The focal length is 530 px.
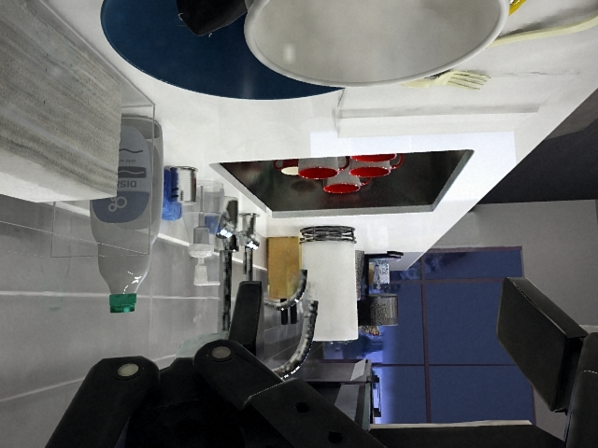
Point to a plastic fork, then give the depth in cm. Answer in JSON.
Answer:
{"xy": [412, 84], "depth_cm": 51.3}

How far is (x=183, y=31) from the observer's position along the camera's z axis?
1.194ft

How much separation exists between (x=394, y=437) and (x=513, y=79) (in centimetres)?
51.5

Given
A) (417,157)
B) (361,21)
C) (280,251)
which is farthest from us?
(280,251)

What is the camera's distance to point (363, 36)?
227 millimetres

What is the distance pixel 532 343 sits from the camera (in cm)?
14.3

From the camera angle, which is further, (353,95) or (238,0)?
(353,95)

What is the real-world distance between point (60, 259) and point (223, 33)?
375mm

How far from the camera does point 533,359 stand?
5.59 inches

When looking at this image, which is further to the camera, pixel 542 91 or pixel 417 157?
pixel 417 157

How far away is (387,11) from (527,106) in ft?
1.45

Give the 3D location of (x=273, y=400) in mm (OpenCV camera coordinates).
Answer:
(-4, 31, 92)

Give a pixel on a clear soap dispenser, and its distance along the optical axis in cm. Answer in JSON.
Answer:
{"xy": [202, 225], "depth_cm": 92.3}

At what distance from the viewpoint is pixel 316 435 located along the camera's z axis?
0.08 metres

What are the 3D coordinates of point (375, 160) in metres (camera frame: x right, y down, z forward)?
(0.157, -0.132, 1.094)

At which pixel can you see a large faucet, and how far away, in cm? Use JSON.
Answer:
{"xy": [306, 339], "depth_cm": 116.0}

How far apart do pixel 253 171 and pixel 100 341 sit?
557 millimetres

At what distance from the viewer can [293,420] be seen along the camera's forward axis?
0.287ft

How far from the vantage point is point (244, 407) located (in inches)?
3.79

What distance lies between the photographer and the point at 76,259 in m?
0.66
